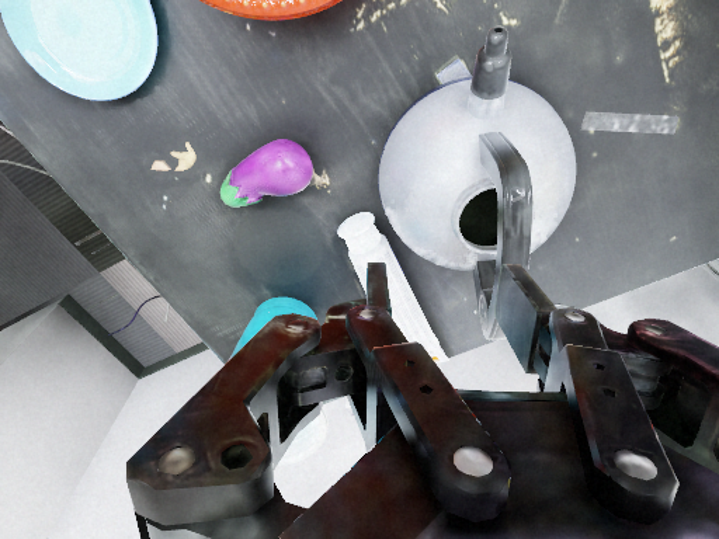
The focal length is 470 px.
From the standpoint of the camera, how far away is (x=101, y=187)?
0.38m

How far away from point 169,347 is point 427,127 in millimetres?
1371

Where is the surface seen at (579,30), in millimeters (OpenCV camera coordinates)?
(147, -160, 312)

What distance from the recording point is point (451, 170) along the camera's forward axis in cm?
28.3

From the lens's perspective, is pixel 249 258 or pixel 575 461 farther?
pixel 249 258

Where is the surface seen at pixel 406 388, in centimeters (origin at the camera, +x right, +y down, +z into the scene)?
(0.9, 2.2, 8.8)

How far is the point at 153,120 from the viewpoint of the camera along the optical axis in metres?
0.35

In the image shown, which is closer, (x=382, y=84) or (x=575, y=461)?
(x=575, y=461)

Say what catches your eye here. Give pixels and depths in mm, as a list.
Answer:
- purple toy eggplant (242,185): 344 mm
- kettle (468,193): 278 mm

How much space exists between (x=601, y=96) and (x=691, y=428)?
0.29 metres

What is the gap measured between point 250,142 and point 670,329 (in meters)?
0.31

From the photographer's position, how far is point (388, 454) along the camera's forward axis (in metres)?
0.08

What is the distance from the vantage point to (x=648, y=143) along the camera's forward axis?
35.1 centimetres

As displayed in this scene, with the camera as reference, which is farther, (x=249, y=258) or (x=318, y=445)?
(x=249, y=258)

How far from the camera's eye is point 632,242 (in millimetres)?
395

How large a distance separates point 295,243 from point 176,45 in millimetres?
170

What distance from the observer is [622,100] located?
0.34m

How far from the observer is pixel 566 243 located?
0.40 metres
